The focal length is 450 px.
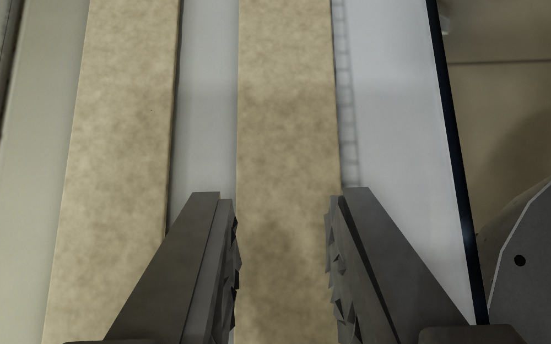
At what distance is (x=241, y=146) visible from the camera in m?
0.107

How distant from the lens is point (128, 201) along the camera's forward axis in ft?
0.341

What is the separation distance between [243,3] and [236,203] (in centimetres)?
5.5

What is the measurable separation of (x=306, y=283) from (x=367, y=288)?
0.050 m

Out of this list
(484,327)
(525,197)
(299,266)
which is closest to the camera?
(484,327)

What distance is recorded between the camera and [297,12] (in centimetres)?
11.8

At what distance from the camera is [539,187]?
0.539 meters

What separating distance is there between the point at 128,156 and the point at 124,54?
2.8cm

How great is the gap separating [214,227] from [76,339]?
0.177ft

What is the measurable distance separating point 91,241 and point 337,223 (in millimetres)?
62

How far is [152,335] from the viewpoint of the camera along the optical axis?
0.135 feet

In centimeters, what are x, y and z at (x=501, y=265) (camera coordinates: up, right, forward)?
(-10.1, 24.6, 48.4)

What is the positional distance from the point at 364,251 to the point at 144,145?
0.070 metres

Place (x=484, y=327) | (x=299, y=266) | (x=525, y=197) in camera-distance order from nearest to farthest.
(x=484, y=327)
(x=299, y=266)
(x=525, y=197)

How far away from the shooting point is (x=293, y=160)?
10.5cm

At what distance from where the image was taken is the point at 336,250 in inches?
2.41

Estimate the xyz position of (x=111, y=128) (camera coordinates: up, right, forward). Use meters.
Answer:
(0.010, -0.039, 0.110)

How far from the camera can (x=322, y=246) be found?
9.8cm

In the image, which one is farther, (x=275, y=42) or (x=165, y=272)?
(x=275, y=42)

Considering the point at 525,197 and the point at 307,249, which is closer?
the point at 307,249

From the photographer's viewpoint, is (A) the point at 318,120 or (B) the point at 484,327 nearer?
(B) the point at 484,327

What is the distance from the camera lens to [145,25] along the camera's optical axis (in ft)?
0.392

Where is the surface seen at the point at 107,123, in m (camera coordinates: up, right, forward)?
(0.012, -0.040, 0.111)
